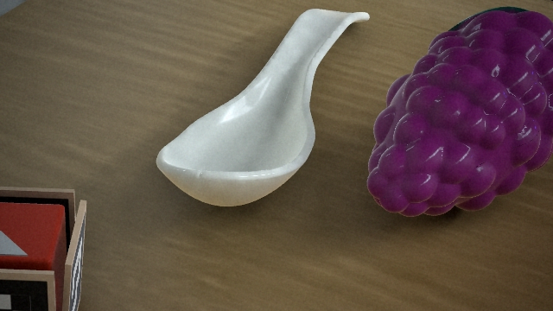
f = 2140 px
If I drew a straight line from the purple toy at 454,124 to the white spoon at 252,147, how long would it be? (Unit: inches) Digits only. 2.7
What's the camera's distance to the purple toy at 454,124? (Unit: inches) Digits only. 21.3
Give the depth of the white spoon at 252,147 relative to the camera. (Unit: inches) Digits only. 23.2
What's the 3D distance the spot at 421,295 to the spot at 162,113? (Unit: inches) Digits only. 4.5
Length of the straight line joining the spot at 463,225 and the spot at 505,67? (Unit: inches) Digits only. 1.7
